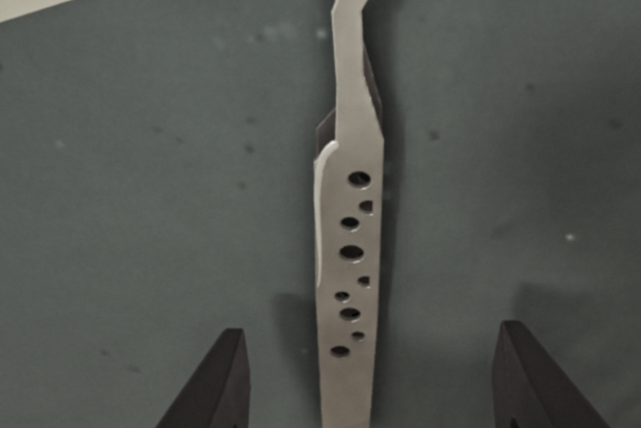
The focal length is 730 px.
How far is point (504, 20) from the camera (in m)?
0.099
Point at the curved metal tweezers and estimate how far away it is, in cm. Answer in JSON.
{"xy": [355, 339], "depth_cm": 13.5}
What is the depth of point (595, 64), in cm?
10.3
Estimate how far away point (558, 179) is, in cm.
11.7
